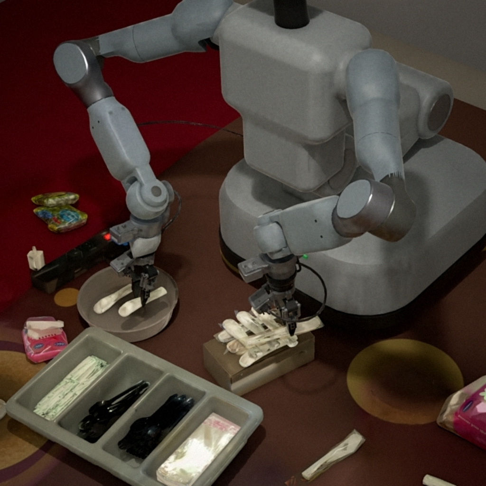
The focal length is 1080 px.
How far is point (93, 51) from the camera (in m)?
2.48
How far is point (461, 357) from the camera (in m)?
2.59
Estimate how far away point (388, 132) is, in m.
2.02
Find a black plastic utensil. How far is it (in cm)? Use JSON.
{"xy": [105, 409], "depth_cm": 242.7}
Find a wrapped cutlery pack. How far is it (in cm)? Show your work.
Position in the image: (279, 332)
Opposite edges: (229, 348), (320, 320)
Apparent span = sqrt((320 - 229)^2 + (348 - 320)^2) = 95 px
True span: about 22.5 cm
Distance = focal length * true span / apparent span = 1080 * 22.5 / 95 = 255.8 cm
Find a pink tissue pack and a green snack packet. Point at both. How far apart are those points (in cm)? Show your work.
Pink tissue pack: at (51, 337), depth: about 262.6 cm
Green snack packet: at (64, 223), depth: about 297.0 cm
Gap across the image: about 28.5 cm
Depth gap = 297.0 - 262.6 = 34.4 cm
Total distance = sqrt(gap across the image^2 + depth gap^2) = sqrt(28.5^2 + 34.4^2) = 44.7 cm
